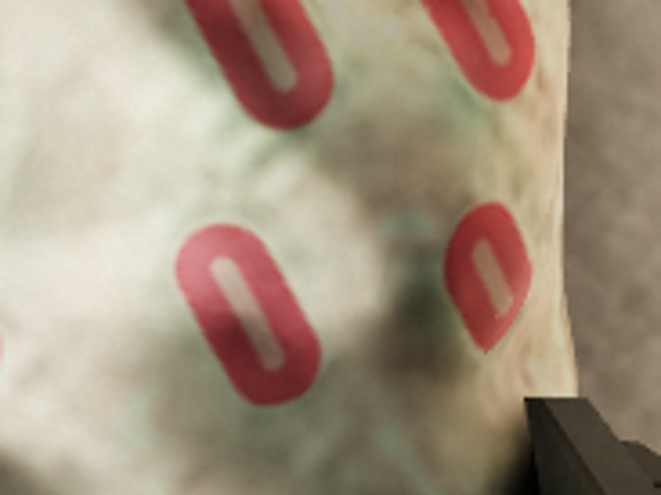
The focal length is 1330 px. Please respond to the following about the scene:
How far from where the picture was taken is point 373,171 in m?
0.124

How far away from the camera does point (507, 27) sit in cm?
13.3

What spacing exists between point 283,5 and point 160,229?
2.4cm

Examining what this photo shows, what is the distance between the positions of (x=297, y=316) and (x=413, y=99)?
23 millimetres

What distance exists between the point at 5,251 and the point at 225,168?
2.3 centimetres

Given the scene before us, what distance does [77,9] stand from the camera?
0.119 m

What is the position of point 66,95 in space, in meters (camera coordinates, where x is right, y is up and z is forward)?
(-0.024, 0.014, 0.120)

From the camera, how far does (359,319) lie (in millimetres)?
129

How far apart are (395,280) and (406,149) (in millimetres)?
13

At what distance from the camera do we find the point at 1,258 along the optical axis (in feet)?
0.406

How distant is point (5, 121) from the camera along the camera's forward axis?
4.76 inches

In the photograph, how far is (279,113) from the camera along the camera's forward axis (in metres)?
0.121

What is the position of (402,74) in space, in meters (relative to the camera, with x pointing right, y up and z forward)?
(0.007, 0.016, 0.125)

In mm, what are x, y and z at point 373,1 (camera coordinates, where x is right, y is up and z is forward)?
(4, 23, 127)

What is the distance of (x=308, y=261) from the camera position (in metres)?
0.126

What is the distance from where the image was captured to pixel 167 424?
4.94 inches
